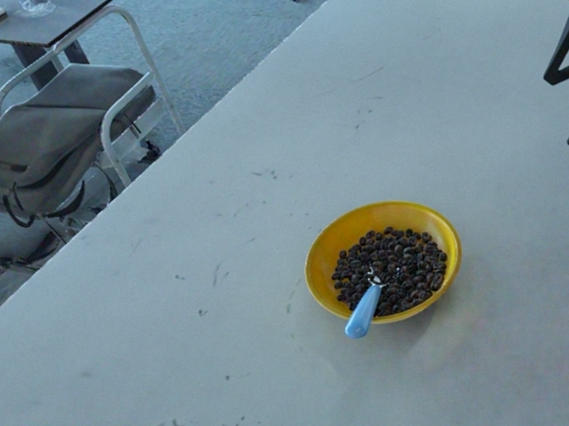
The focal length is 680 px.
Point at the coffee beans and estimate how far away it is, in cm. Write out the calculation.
Position in the image: (354, 266)
Edge pixels: (334, 284), (447, 256)
Span in the image = sqrt((447 - 334)**2 + (284 - 256)**2) = 116 px
Actual span ~ 11.3 cm
Depth = focal length * actual span / span in the image = 680 * 11.3 / 116 = 66.2 cm
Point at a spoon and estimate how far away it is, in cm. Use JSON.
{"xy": [359, 318], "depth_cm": 58.7}
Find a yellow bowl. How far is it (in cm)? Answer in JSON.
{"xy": [319, 286], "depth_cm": 65.6}
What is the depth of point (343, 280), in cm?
68.9
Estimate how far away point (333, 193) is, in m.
0.817
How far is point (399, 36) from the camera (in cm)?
107.1
